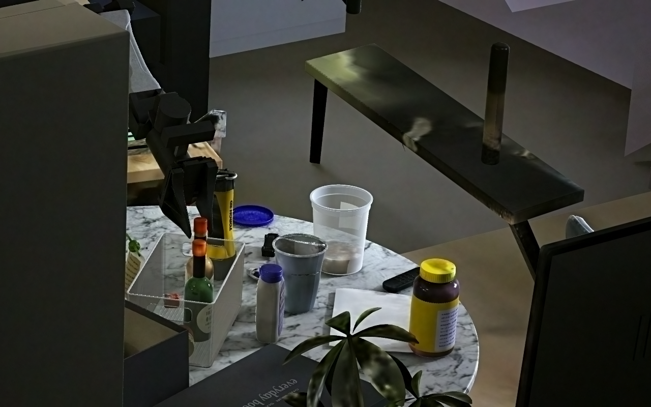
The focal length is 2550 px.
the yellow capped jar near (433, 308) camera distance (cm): 435
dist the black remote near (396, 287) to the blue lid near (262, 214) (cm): 40
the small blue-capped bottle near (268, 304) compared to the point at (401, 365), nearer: point at (401, 365)
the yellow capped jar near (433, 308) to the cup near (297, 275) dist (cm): 27
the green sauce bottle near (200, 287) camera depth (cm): 435
